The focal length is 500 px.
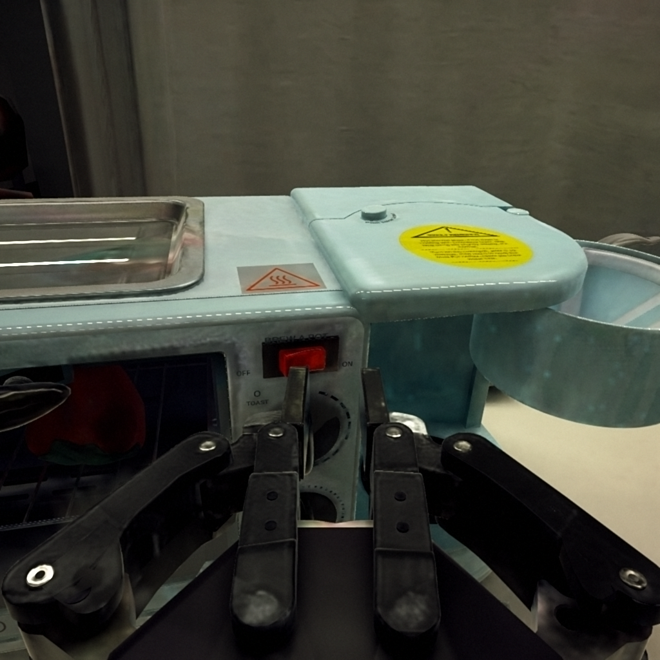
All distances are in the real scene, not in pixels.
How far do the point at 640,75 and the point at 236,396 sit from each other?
1.05 metres

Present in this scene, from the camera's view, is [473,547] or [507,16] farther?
[507,16]

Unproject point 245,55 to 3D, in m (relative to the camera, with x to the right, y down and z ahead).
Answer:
(-0.167, -0.540, 0.991)

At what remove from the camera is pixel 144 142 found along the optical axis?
1103 millimetres

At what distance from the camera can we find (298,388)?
169mm

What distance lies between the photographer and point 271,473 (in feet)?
0.40

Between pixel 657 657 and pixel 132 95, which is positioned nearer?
pixel 657 657

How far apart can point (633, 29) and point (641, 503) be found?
0.88 meters

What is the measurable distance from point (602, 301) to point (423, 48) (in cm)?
82.0

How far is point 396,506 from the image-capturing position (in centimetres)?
11.1

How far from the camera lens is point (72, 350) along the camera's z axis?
0.18 meters

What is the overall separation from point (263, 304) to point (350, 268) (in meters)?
0.04

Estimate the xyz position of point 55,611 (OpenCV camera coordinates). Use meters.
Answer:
(-0.052, 0.054, 0.096)

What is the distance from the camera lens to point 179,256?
0.763 ft

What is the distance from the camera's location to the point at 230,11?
0.96 m

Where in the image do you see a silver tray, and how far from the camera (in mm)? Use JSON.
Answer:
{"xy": [39, 229], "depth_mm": 291}

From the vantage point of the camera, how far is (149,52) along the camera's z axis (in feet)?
3.25
